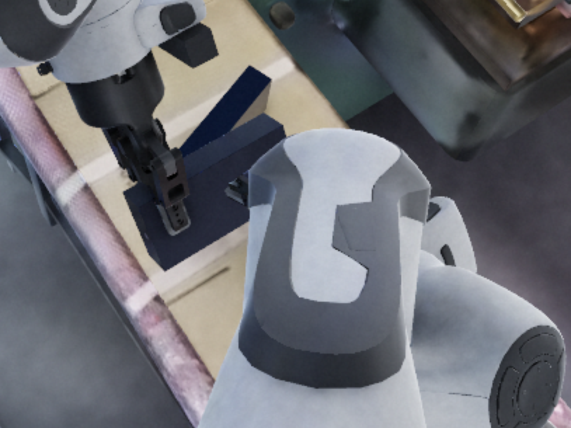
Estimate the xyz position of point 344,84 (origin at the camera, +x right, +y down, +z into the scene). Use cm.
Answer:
(11.6, -25.5, 184.3)

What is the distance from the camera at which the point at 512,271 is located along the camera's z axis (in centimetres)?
193.4

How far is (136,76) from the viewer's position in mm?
729

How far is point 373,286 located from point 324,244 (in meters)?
0.037

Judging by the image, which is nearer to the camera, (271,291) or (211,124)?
(271,291)

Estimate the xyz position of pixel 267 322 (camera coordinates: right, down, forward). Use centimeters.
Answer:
(-0.7, 3.9, 33.8)

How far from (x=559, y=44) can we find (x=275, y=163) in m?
0.870

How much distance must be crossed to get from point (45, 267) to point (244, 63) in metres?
0.783

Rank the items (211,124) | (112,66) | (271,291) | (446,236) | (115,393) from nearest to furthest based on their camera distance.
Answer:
(271,291) → (446,236) → (112,66) → (211,124) → (115,393)

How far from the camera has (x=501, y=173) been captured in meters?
2.022

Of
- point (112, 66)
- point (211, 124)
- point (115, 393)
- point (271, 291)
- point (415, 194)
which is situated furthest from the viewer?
point (115, 393)

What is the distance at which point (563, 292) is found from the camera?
192.8cm

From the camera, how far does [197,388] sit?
1.076 m

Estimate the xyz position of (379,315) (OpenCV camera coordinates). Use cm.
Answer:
(3.4, 3.7, 34.6)

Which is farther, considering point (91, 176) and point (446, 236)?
point (91, 176)

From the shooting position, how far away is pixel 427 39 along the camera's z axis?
130.4 centimetres

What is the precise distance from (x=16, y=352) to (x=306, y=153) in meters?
1.403

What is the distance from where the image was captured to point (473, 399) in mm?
504

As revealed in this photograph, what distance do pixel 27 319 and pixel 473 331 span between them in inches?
55.44

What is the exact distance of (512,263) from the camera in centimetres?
194.2

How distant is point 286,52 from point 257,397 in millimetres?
975

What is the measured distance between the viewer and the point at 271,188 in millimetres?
475
